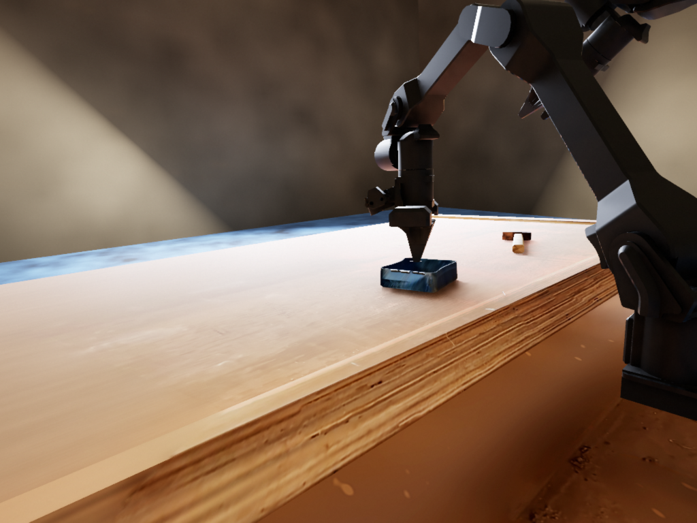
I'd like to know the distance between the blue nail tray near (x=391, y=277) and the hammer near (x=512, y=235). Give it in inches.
Roughly 21.9 inches in a straight line.

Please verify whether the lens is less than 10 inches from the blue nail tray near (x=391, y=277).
nope

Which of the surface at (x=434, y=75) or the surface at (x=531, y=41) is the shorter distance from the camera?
The closer one is the surface at (x=531, y=41).

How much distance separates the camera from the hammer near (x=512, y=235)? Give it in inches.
It's 45.0 inches away.

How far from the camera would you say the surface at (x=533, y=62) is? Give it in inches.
It's about 16.7 inches away.

